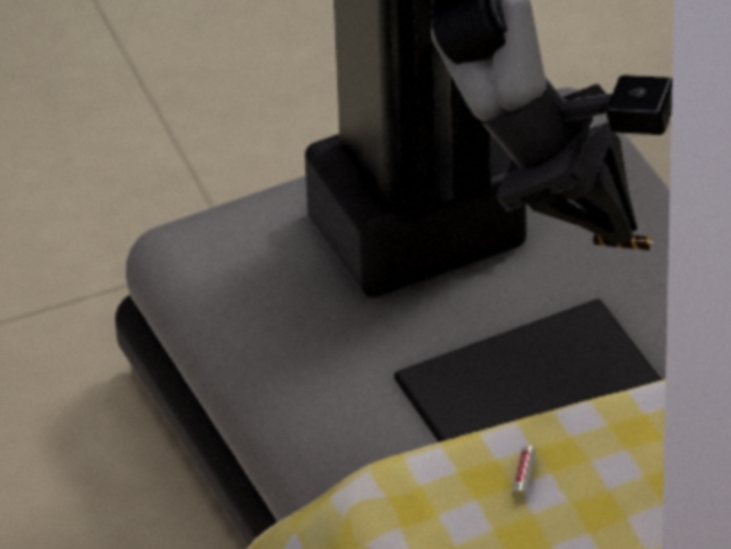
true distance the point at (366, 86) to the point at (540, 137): 0.59 m.
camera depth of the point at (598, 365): 3.89 m.
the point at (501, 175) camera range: 3.95 m.
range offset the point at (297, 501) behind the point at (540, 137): 0.52 m.
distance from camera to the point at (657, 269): 3.98 m.
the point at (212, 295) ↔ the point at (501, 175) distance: 0.27 m.
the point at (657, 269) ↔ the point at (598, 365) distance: 0.14 m.
